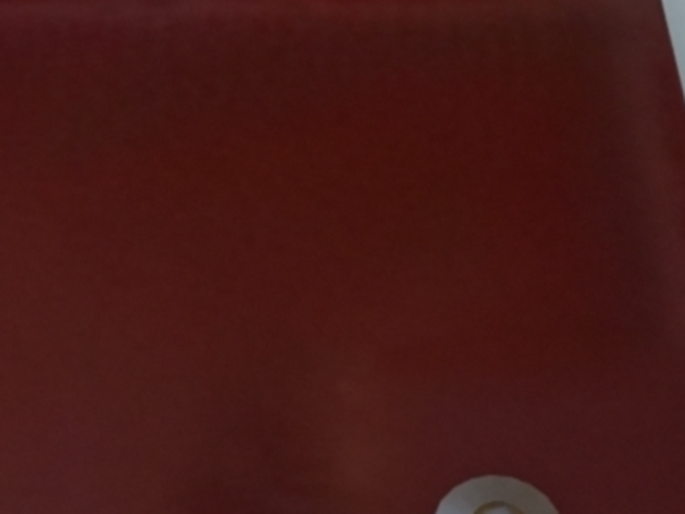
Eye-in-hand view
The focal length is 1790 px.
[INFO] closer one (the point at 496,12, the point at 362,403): The point at 362,403
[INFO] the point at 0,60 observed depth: 0.147 meters
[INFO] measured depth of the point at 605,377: 0.131 meters
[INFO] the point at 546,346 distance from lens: 0.132 meters
